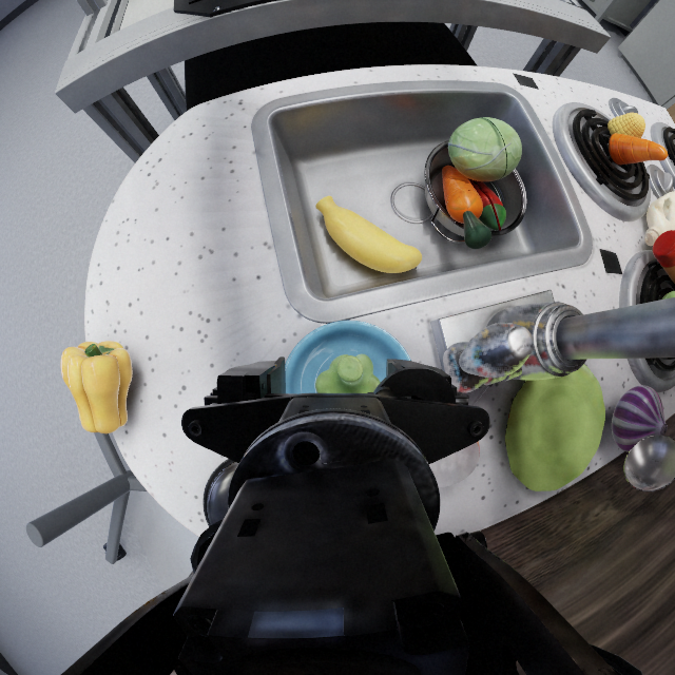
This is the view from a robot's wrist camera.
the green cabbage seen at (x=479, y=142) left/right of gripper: Right
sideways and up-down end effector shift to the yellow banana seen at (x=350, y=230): Right: 0.4 inches, then up: 3.9 inches
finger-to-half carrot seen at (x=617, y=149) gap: 12.7 inches
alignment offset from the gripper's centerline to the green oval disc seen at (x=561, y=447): Right: 6.8 inches, then down: 2.6 inches
